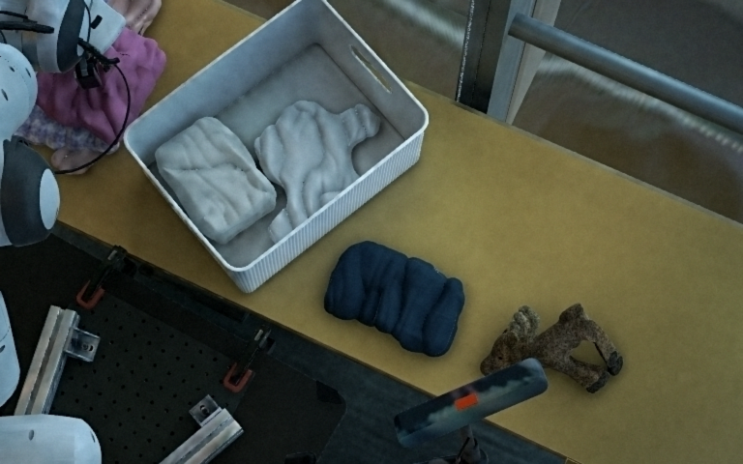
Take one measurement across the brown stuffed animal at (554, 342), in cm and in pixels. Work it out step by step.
True size ≈ 18.3 cm
Opposite edges: (501, 334), (620, 353)
Size in pixels = √((620 - 501)² + (353 - 334)²) = 121 px
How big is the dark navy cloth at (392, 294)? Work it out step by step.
True size ≈ 20.8 cm
Opposite edges: (334, 268), (457, 324)
Size in pixels = √((457 - 334)² + (324 - 268)²) = 135 px
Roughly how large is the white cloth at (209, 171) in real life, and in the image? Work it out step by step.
True size ≈ 18.3 cm
Opposite edges: (181, 131), (249, 227)
Size in pixels = √((249 - 181)² + (227 - 131)²) = 118 px
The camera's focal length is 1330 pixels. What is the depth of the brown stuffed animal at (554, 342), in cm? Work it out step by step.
Depth = focal length · true size / size in pixels = 1330 · 18.3 / 121 = 201.1 cm
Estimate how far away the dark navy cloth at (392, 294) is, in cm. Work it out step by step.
Depth = focal length · true size / size in pixels = 1330 · 20.8 / 135 = 204.9 cm
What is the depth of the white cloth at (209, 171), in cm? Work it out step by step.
Depth = focal length · true size / size in pixels = 1330 · 18.3 / 118 = 206.3 cm
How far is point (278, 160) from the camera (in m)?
2.103
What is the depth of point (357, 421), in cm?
276.3
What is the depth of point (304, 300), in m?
2.068
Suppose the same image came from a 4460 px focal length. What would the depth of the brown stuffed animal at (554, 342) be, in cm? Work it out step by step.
Depth = focal length · true size / size in pixels = 4460 · 18.3 / 121 = 674.5 cm
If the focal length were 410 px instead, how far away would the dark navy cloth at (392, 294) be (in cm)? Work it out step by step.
Depth = focal length · true size / size in pixels = 410 · 20.8 / 135 = 63.2 cm
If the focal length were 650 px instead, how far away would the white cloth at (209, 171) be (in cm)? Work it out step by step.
Depth = focal length · true size / size in pixels = 650 · 18.3 / 118 = 100.8 cm
